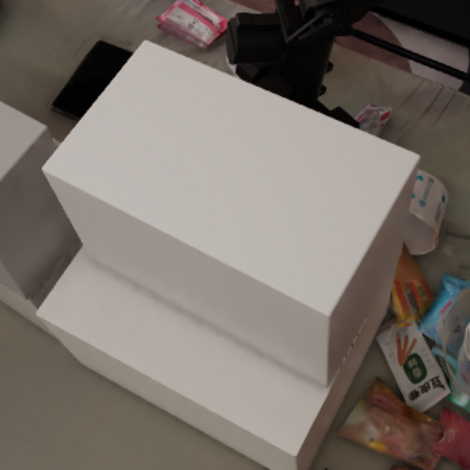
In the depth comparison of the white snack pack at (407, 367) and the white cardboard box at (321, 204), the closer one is the white cardboard box.
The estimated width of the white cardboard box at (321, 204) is 14.3 in.
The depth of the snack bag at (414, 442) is 41.3 in.
